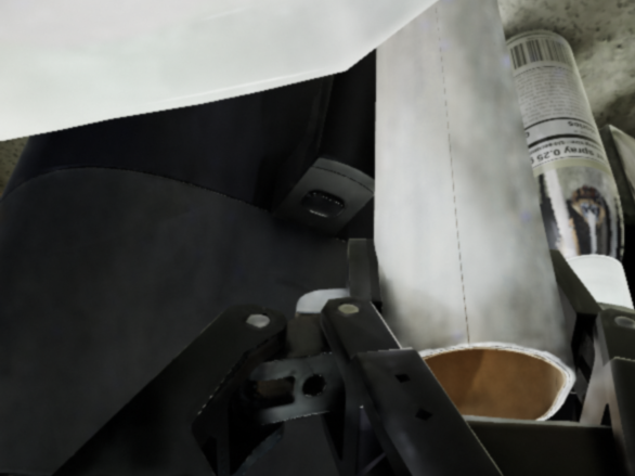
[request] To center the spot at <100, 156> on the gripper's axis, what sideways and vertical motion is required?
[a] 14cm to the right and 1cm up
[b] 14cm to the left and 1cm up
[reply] [b]
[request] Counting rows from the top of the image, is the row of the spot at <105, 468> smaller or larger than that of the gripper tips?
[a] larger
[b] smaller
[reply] [a]
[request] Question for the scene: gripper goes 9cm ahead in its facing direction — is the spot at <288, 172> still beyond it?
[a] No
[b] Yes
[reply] [b]
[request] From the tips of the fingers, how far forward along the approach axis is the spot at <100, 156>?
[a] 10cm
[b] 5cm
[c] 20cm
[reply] [a]
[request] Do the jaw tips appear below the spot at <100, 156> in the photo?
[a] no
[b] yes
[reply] [b]
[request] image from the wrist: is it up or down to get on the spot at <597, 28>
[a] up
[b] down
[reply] [a]
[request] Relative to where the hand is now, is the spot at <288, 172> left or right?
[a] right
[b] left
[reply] [b]
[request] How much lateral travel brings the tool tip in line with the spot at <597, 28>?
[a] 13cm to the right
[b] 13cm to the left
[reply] [a]
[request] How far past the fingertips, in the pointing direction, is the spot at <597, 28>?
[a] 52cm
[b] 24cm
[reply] [b]
